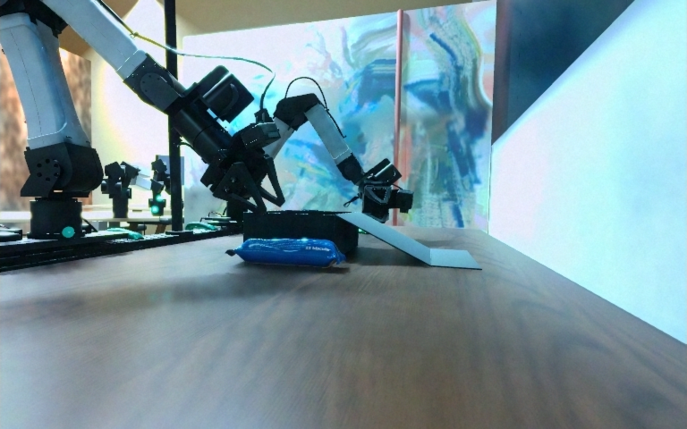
the blue long snack packet @ (320, 257) breadth (inches):
1.6
measured depth of the blue long snack packet @ (320, 257) (inches):
18.6
longest side of the blue long snack packet @ (320, 257) (inches):
6.4
